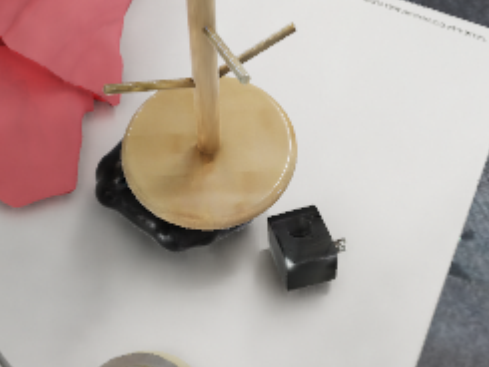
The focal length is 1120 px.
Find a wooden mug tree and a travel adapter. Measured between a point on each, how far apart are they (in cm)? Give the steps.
Wooden mug tree: at (182, 150), depth ≈ 105.8 cm
Travel adapter: at (312, 264), depth ≈ 104.8 cm
Offset in the image plane ≈ 16.3 cm
Depth offset = 105.8 - 104.8 = 1.0 cm
Distance = √(offset in the image plane² + depth offset²) = √(16.3² + 1.0²) = 16.3 cm
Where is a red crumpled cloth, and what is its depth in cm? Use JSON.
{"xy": [28, 18], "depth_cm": 116.2}
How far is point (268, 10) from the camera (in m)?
1.276
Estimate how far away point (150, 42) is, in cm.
123.7
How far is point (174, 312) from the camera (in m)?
1.058
